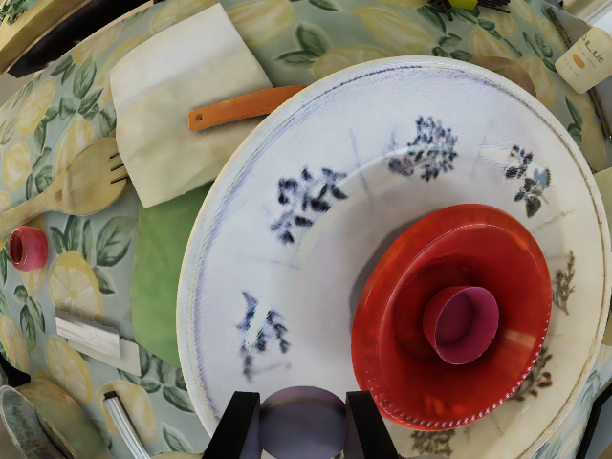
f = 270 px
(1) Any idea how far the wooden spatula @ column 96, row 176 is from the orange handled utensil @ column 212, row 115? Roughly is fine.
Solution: Around 5in
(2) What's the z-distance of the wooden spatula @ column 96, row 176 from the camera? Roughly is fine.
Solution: Around 7in
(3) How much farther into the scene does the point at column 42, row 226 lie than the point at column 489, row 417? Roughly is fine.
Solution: Around 1in
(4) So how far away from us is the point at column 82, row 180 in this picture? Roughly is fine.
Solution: Around 7in
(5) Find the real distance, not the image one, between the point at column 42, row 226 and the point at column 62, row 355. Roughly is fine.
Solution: Around 5in
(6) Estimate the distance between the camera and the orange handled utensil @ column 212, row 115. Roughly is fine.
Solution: Around 7in
